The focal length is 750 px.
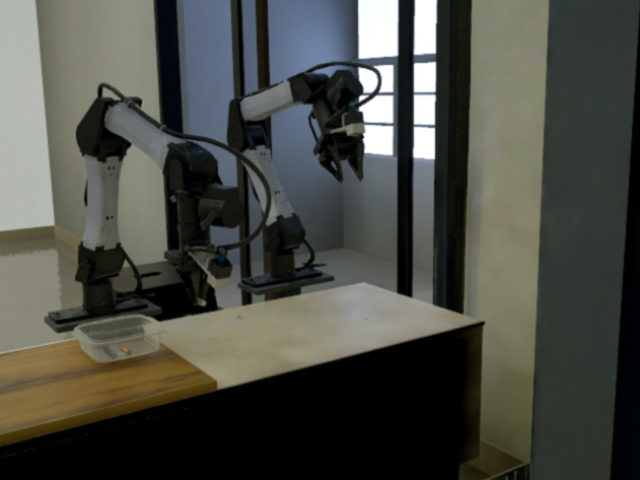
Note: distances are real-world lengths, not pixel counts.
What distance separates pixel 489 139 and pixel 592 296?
0.415 meters

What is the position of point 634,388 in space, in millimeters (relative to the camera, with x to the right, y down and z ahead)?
(636, 299, 1514)

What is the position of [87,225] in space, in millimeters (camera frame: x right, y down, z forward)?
(-475, -29, 1528)

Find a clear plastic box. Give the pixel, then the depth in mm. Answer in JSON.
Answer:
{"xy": [103, 347], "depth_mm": 1264}

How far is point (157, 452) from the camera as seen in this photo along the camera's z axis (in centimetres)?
116.0

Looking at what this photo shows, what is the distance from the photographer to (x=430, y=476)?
1.515m

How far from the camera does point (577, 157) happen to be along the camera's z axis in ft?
4.870

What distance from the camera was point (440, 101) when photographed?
6.089 ft

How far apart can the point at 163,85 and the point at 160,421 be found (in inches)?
88.51

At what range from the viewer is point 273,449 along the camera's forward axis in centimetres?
128.3

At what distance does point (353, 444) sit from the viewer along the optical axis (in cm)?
138.5

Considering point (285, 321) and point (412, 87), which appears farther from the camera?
point (412, 87)

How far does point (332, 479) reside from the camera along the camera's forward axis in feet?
4.490

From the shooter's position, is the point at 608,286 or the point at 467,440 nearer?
the point at 608,286

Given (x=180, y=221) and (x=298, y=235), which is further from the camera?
(x=298, y=235)

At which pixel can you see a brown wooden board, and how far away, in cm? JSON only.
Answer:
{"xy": [41, 395], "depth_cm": 114.8}

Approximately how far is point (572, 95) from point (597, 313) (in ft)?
1.421

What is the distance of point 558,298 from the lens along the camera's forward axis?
156.7 centimetres

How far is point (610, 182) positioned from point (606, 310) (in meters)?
0.252
